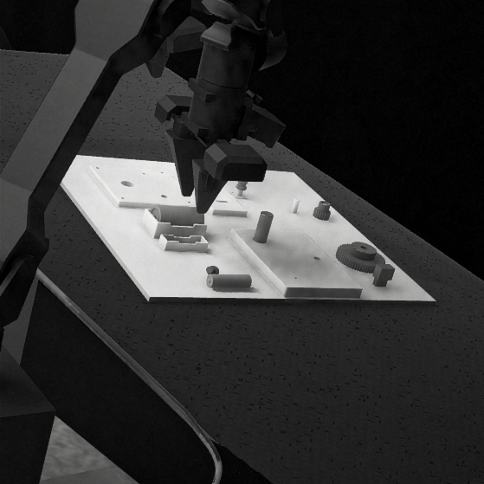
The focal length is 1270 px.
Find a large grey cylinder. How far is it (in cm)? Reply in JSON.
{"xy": [176, 212], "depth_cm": 148.8}
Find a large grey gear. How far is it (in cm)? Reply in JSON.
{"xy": [345, 254], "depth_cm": 157.2}
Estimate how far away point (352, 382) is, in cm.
130.5
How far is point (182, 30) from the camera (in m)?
1.572
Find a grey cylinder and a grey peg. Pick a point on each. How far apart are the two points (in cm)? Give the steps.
Grey cylinder: pixel (243, 283), depth ~ 141.2 cm
Grey peg: pixel (262, 227), depth ~ 151.2 cm
Gap in the image plane ~ 6.6 cm
Depth gap = 151.2 - 141.2 = 10.0 cm
Distance = sqrt(gap in the image plane**2 + depth gap**2) = sqrt(6.6**2 + 10.0**2) = 12.0 cm
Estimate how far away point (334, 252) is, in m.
1.597
